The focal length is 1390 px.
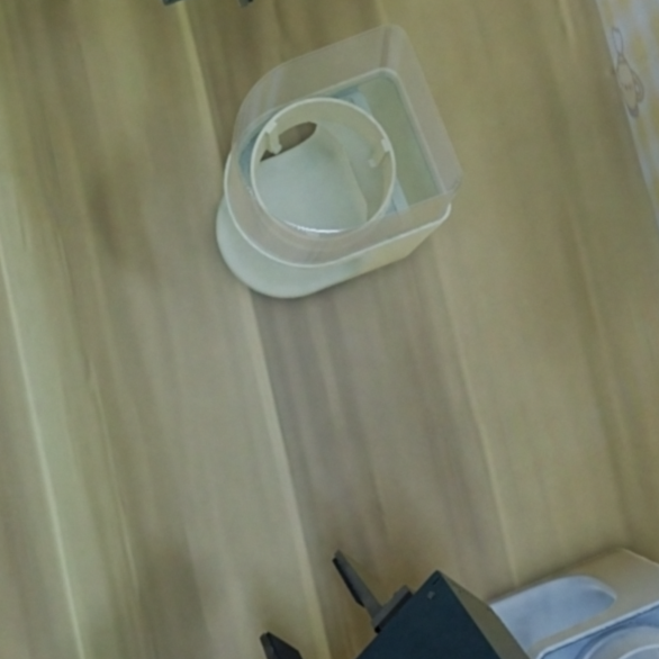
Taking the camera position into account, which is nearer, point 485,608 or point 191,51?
point 485,608

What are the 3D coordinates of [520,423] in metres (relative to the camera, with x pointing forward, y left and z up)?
(1.006, -0.137, -0.067)

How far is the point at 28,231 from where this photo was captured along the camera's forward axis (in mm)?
1000

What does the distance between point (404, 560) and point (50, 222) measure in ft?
1.15

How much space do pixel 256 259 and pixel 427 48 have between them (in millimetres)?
201

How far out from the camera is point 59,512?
3.254 ft

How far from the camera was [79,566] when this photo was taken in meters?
0.99

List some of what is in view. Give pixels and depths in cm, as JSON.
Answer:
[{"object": "cream cup dispenser", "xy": [251, 269], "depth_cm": 99.2}]

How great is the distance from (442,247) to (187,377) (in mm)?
207

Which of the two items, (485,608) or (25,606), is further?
(25,606)

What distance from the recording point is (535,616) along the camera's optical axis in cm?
99.4

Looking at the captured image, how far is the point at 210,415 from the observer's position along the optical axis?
99.9cm

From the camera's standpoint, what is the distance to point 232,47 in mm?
1012

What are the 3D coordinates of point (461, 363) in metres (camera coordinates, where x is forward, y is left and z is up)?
(1.007, -0.095, -0.024)

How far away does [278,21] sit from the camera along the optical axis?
1014 mm

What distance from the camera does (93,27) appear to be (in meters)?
1.01

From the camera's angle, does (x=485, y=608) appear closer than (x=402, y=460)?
Yes

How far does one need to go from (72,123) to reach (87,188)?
0.05 meters
